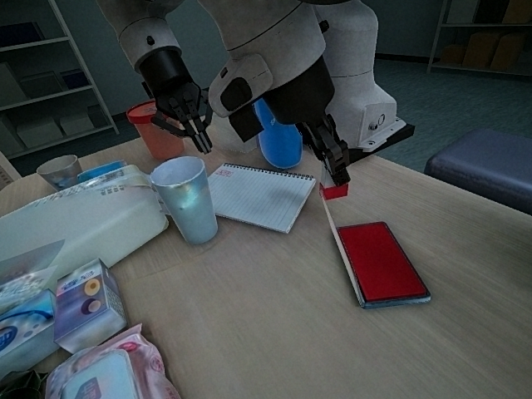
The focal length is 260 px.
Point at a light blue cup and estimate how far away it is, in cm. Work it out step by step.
Position in the image: (171, 179)
Endpoints: (170, 159), (214, 235)
Size in the image = √((214 − 170)² + (235 − 159)²) = 88 px
Real size ≈ 13.1 cm
Depth = focal length × real size ÷ size in the image = 260 × 13.1 ÷ 88 = 38.7 cm
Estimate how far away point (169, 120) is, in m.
0.60
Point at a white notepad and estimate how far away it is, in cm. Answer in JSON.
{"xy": [247, 198], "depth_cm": 46.9}
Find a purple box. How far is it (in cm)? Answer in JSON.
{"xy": [95, 299], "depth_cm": 29.6}
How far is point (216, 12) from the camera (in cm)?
22.2
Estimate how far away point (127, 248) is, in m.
0.39
